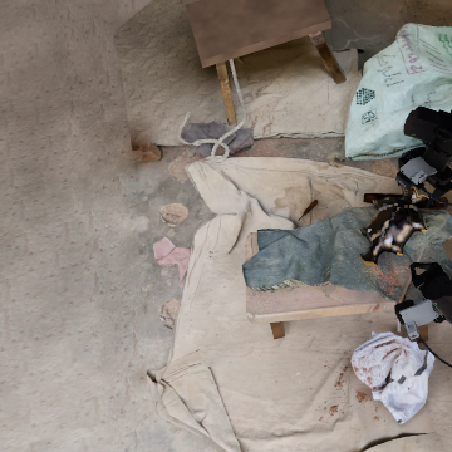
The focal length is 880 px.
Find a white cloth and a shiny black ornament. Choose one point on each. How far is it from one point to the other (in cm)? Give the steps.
White cloth: pixel (389, 363), depth ≈ 206.7 cm
Shiny black ornament: pixel (399, 214), depth ≈ 197.4 cm
Offset across the image ≈ 35.2 cm
Depth offset = 206.7 - 197.4 = 9.3 cm
Straight-line distance = √(offset across the image² + depth offset²) = √(35.2² + 9.3²) = 36.4 cm
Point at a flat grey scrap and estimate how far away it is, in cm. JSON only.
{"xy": [191, 128], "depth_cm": 254.2}
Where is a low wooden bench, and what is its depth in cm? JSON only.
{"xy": [271, 309], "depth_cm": 198.7}
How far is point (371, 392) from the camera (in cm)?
210.7
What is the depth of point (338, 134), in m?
2.526
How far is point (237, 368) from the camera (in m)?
2.162
